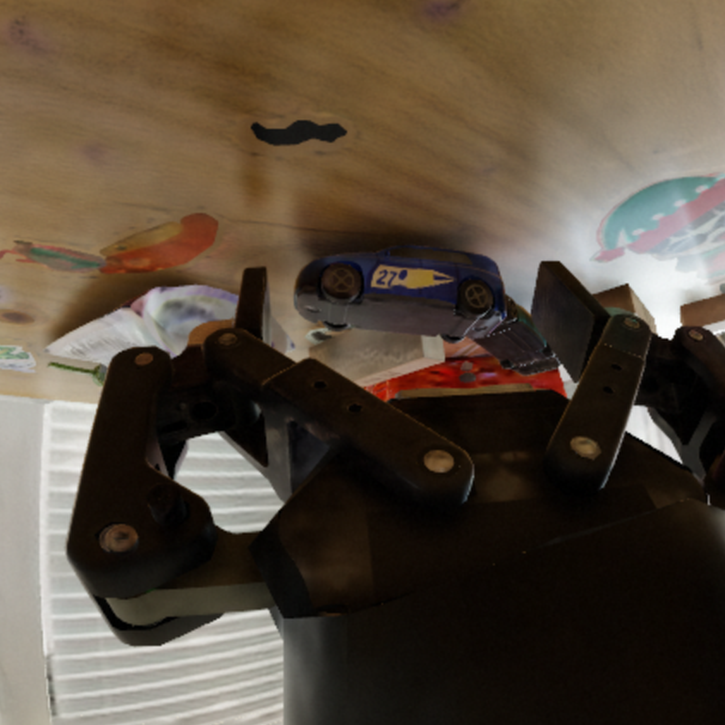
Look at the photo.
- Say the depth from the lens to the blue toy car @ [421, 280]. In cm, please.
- 15.5 cm
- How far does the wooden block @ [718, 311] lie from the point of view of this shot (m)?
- 0.218 m
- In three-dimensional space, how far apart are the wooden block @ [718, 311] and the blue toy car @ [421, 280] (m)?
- 0.196 m
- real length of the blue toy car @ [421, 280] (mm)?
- 65 mm
